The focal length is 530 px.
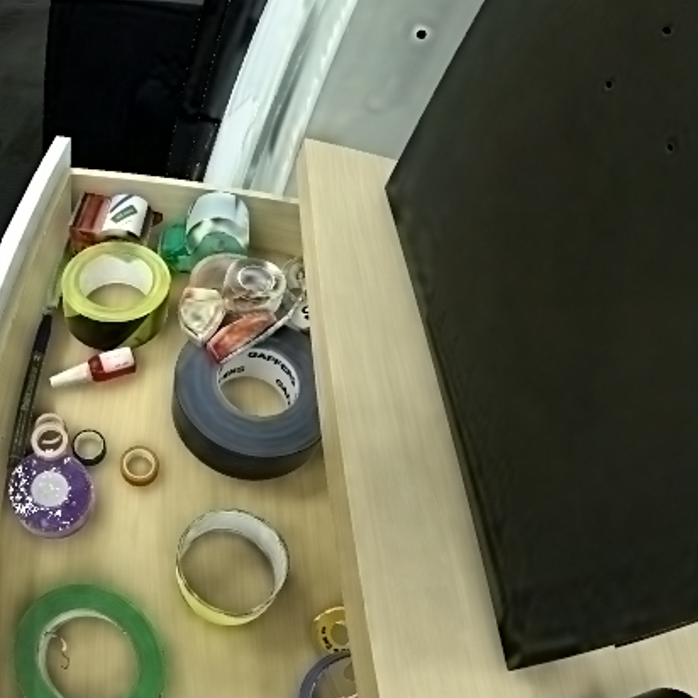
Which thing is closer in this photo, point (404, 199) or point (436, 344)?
point (436, 344)

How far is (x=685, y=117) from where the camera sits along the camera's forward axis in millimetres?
202

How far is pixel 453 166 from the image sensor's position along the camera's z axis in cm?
41.5

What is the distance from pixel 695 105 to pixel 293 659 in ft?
1.52

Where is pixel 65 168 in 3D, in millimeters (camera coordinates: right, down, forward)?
(-325, -209, 524)

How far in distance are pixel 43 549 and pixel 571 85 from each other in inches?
20.24

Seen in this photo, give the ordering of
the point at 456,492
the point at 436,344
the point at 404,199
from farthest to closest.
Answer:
the point at 404,199 > the point at 436,344 > the point at 456,492

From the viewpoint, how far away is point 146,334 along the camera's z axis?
50.9 cm

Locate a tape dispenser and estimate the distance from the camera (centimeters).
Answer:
(207,307), 49.1 centimeters

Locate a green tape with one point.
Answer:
(141,693)

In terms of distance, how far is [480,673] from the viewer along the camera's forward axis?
10.69 inches

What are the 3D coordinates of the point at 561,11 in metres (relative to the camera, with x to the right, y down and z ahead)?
(0.139, -0.234, 0.291)

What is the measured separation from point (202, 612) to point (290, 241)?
0.45m

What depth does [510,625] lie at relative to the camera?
0.920 feet

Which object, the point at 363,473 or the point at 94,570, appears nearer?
the point at 363,473

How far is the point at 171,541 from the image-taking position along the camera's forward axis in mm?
409

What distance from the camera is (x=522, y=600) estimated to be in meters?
0.28

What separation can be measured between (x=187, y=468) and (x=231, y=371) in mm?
109

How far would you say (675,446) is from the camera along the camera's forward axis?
19.8 cm

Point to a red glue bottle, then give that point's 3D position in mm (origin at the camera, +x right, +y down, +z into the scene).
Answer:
[116, 365], at (-221, 13, 470)
